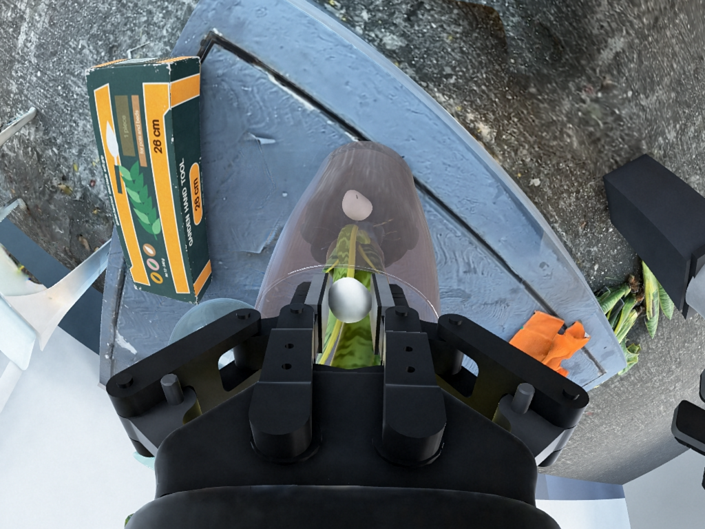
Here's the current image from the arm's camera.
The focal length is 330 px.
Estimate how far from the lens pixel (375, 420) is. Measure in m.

0.07 meters.

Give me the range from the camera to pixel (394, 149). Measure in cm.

30 centimeters.

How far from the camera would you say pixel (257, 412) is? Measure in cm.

6 centimeters.

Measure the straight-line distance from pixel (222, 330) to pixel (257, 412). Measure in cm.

5 centimeters.

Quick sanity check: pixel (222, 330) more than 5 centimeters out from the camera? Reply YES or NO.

YES.

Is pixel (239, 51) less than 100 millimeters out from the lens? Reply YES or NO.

NO.

